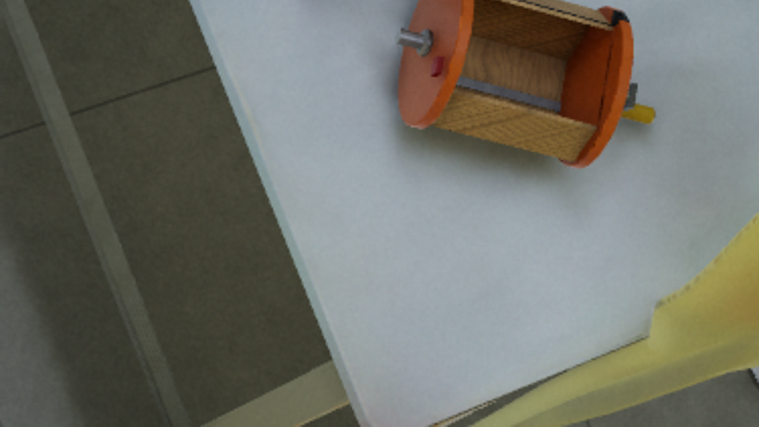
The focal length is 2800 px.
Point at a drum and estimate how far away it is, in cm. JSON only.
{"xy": [543, 55], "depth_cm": 224.6}
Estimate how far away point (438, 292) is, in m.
2.18
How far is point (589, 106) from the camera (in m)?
2.18
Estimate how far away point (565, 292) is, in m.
2.22
